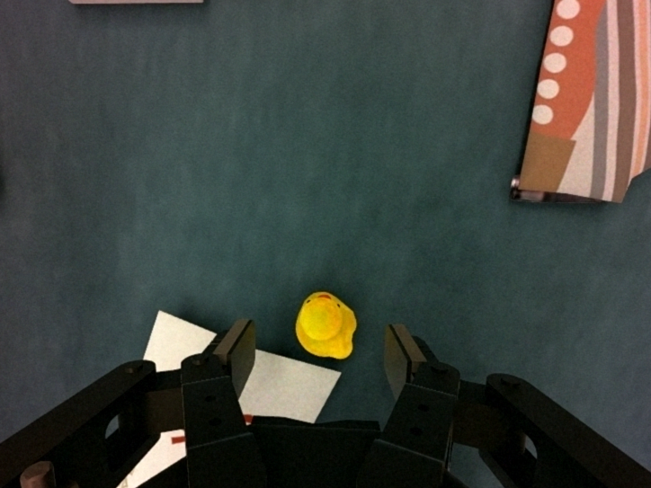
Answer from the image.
Q1. vertical offset of point [71, 49] from the tool axis in the gripper's frame?
A1. 14.6 cm up

Q2. Quick one: fingertip distance to point [86, 298]?
A2. about 16.3 cm

Q3. How should I move, left or right, to get my gripper in line with point [17, 141]?
A3. left

Q4. How far into the scene is the yellow rubber duck located at [317, 332], counting from the camera?
A4. about 17.6 cm

Q5. distance left right from fingers to point [71, 49]?
A5. 14.2 cm to the left

Q6. How far must the jaws travel forward to reach the level of point [71, 49]?
A6. about 6.2 cm

Q7. After going 13 cm forward, am I still short of point [17, 141]? (Y/N)
A7. N

